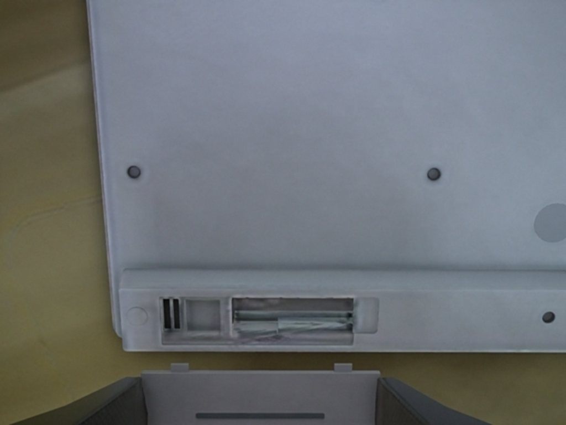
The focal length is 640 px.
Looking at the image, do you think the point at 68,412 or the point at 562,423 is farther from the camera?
the point at 562,423

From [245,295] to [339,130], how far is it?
2.32 inches

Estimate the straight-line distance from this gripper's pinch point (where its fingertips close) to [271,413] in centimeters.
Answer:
0.4

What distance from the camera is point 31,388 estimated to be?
234 mm

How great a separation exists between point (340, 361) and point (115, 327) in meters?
0.080

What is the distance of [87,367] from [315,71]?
133 mm

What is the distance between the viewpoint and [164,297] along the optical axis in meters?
0.202

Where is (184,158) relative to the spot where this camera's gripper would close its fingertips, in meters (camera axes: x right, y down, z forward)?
(-0.025, -0.065, 0.031)

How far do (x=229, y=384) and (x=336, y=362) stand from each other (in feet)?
0.250

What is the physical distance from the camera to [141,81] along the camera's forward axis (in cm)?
19.0

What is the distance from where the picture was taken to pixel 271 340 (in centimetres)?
20.7

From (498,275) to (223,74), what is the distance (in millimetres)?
108

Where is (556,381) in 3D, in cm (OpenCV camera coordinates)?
(10.0, 6.2, 23.4)

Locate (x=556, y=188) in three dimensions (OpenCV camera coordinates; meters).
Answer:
(0.086, -0.008, 0.200)

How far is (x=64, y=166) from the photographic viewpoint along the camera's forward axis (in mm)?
209

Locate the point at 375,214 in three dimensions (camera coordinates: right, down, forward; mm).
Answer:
(29, 1, 203)

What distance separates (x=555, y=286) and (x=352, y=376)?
0.265 ft

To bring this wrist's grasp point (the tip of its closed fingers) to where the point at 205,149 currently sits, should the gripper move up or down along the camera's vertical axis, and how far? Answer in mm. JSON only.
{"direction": "up", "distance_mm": 68}

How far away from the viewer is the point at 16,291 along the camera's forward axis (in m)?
0.222

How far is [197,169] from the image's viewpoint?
198 millimetres

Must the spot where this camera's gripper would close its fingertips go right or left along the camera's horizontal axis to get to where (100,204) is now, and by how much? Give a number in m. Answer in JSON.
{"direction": "left", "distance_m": 0.055}

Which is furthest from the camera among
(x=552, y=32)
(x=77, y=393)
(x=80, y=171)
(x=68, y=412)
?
(x=77, y=393)

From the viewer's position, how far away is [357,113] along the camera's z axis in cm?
19.3

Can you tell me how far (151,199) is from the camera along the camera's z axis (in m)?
0.201

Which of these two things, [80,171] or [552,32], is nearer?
[552,32]

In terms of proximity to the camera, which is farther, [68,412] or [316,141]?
[316,141]

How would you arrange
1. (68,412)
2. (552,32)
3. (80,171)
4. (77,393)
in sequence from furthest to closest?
1. (77,393)
2. (80,171)
3. (552,32)
4. (68,412)
